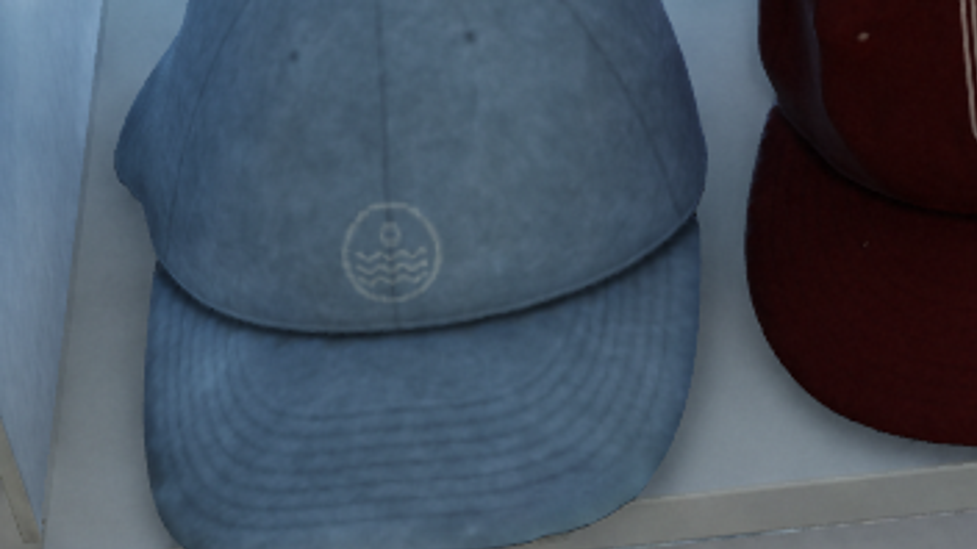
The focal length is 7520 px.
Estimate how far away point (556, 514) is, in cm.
205.4
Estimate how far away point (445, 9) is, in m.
2.079
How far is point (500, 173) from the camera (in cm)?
207.9
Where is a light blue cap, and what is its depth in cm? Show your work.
Pixel: (320, 195)
Edge pixels: (153, 284), (698, 284)
Size in the image = 698 − 153 = 545 px
Physical size ≈ 15.9 cm
Depth = focal length × physical size / size in the image = 7520 × 15.9 / 545 = 219.4 cm
